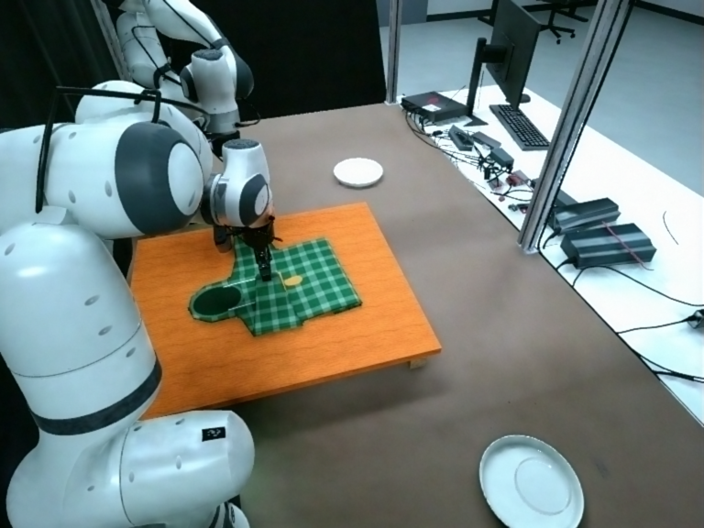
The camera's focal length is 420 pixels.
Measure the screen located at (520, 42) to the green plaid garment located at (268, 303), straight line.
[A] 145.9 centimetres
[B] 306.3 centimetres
A
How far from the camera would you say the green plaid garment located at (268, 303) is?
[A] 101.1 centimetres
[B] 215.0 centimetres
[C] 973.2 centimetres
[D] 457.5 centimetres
A
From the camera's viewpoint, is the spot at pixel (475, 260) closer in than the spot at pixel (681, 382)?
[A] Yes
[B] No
B
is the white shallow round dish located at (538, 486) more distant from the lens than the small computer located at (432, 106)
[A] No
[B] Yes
A
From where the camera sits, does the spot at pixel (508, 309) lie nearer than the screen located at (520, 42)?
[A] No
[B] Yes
B
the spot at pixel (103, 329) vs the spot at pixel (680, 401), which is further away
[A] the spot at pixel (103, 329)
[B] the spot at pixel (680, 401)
B
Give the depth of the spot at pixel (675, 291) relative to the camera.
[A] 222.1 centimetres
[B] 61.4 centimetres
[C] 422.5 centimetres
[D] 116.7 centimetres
D
